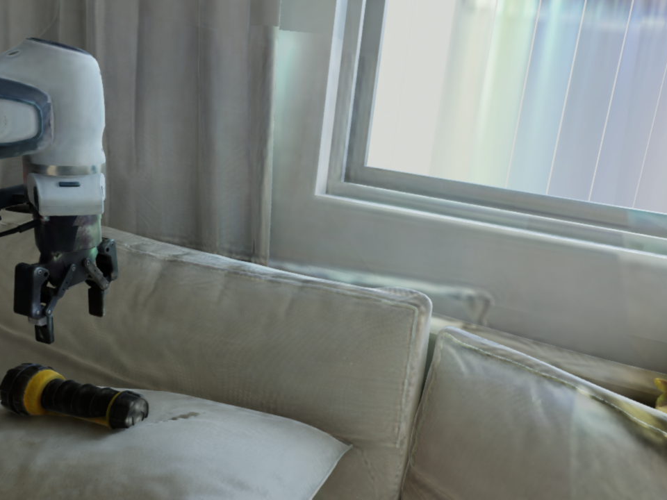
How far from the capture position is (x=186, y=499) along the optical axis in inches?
24.63

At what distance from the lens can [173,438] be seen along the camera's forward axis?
0.71 meters

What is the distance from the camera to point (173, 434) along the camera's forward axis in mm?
715

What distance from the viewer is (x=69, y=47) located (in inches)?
25.55

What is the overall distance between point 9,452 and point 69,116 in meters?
0.41

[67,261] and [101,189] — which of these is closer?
[101,189]

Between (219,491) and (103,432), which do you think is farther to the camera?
(103,432)

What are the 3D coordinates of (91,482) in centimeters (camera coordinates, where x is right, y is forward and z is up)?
(-26.4, 66.1, -25.2)

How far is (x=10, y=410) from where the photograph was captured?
0.81 metres

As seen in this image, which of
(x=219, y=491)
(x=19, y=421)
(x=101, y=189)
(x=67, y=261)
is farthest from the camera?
(x=19, y=421)

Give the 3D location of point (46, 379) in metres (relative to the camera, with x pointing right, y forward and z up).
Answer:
(-0.379, 0.802, -0.171)

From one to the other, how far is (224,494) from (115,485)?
120mm

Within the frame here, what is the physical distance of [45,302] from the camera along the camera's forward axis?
2.376ft

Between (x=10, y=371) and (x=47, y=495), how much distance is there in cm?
21.7

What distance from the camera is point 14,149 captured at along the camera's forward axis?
2.053 feet

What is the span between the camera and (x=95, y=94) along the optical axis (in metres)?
0.67

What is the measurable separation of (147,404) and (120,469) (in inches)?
4.75

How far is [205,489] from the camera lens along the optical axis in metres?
0.64

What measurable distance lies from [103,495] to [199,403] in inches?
7.94

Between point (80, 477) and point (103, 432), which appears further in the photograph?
point (103, 432)

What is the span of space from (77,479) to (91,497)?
0.04m

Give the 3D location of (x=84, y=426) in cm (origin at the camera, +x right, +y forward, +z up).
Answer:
(-31.7, 77.1, -22.3)

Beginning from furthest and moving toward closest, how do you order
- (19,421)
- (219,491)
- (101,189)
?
(19,421)
(101,189)
(219,491)
